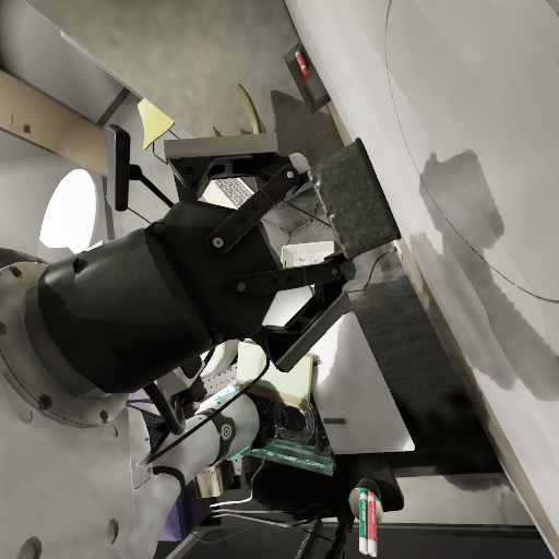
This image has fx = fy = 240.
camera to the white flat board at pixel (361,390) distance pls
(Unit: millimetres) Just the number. 551
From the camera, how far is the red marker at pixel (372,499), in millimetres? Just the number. 527
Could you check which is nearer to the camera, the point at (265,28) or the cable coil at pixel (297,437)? cable coil at pixel (297,437)
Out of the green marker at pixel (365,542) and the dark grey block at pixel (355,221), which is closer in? dark grey block
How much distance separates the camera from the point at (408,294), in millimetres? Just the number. 1446
